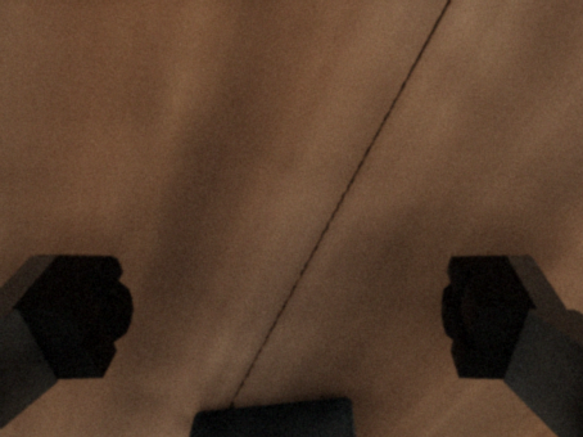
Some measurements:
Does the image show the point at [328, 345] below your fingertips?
yep
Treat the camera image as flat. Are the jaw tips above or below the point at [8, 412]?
above
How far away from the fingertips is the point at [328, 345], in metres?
0.062 metres
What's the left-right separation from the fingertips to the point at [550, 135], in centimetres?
6.2 centimetres to the right
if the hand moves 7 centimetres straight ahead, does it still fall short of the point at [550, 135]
nope
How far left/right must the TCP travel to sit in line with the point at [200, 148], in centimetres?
2.2 centimetres to the left
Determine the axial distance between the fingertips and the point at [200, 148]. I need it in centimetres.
2.9 centimetres
